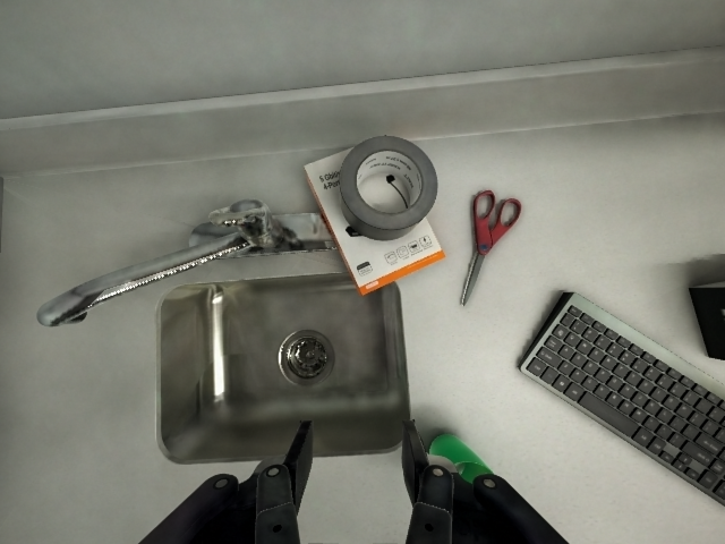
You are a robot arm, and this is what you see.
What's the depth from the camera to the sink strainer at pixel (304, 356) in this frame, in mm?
approx. 555 millimetres

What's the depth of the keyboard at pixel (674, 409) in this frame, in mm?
approx. 337 millimetres

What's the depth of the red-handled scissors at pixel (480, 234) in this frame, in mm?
approx. 371 millimetres

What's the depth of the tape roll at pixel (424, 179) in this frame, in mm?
approx. 296 millimetres

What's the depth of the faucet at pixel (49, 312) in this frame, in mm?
approx. 238 millimetres

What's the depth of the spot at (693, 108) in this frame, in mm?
approx. 373 millimetres

